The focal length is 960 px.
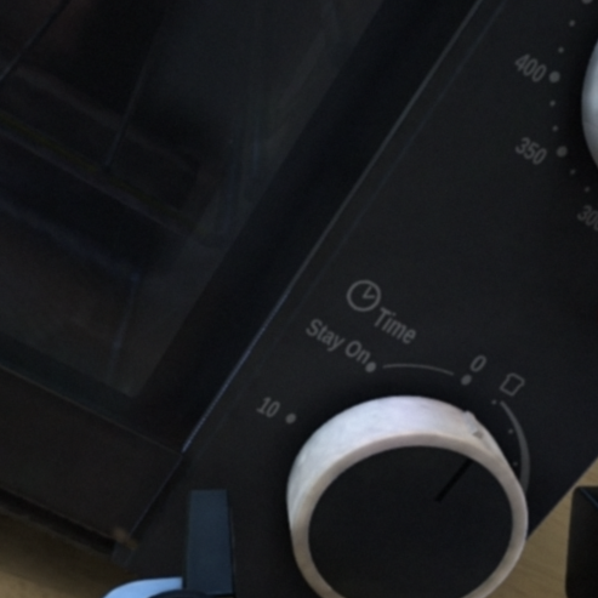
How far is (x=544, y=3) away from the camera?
0.506 feet

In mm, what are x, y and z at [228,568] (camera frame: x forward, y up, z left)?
(132, -37, 10)

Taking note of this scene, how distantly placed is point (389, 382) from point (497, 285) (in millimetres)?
26

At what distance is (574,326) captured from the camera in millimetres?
178

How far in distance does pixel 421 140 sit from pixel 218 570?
0.252 feet

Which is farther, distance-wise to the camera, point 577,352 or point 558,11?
point 577,352

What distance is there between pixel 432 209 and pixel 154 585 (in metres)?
0.08

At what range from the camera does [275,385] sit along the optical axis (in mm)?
177

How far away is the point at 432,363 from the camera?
0.584 ft

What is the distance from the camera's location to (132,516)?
184 mm

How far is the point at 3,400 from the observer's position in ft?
0.56

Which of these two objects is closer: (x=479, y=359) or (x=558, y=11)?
(x=558, y=11)

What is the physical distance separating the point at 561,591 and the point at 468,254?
0.20 meters

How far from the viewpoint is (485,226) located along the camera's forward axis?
0.552 feet

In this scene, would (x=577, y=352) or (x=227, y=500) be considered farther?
(x=577, y=352)

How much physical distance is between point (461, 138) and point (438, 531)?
68 millimetres

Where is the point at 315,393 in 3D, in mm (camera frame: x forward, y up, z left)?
(178, -18, -3)

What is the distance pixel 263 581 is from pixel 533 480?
0.06 metres

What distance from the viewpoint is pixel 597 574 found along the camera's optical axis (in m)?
0.15

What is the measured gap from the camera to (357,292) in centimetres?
17.1

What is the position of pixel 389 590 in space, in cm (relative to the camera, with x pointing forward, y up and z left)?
(17.6, -5.3, -1.7)
